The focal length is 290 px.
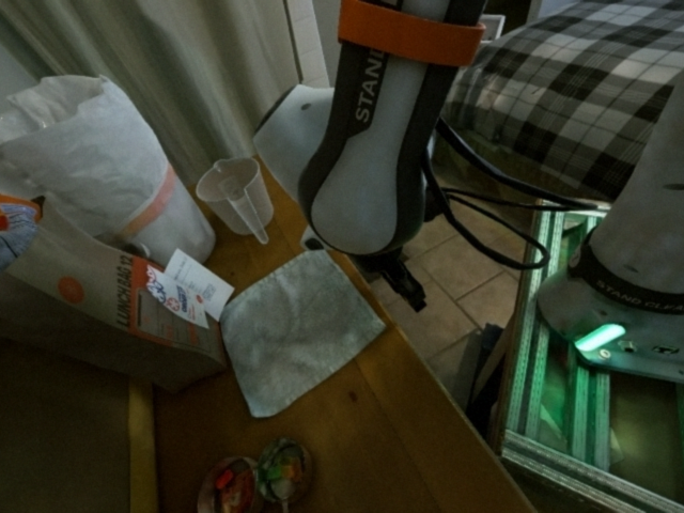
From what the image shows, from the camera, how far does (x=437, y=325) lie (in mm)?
1323

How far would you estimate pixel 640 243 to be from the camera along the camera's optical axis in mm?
295

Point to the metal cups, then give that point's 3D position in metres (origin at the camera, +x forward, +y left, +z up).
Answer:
(263,486), at (0.336, 0.092, -0.269)

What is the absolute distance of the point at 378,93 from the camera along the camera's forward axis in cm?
14.8

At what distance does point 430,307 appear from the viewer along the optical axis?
1383 mm

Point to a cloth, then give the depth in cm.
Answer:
(267, 341), 46.7 cm

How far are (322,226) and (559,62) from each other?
1445 mm

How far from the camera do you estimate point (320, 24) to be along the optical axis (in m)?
1.219

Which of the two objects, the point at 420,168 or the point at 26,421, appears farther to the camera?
the point at 26,421

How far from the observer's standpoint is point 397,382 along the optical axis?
0.396 meters

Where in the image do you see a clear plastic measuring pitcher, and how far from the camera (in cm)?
[242,202], 53.6 cm

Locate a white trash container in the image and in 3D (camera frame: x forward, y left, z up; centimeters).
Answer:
(66, 160), at (34.8, 33.8, 11.7)

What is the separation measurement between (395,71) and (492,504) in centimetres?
40.8

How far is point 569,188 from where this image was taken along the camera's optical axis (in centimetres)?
118.6

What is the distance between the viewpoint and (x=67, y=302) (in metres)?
0.273

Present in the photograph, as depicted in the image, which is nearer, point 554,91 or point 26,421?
point 26,421

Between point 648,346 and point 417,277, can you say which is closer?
point 648,346

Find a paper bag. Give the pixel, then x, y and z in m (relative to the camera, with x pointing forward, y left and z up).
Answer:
(37, 309), at (0.259, 0.279, -0.049)

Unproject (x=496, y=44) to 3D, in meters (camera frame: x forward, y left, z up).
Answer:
(1.320, -0.692, 0.952)

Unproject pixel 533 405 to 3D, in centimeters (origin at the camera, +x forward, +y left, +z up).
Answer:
(40.1, -26.1, -20.3)

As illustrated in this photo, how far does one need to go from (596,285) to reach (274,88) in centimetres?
126.3

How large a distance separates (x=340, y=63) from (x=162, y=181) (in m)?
0.448
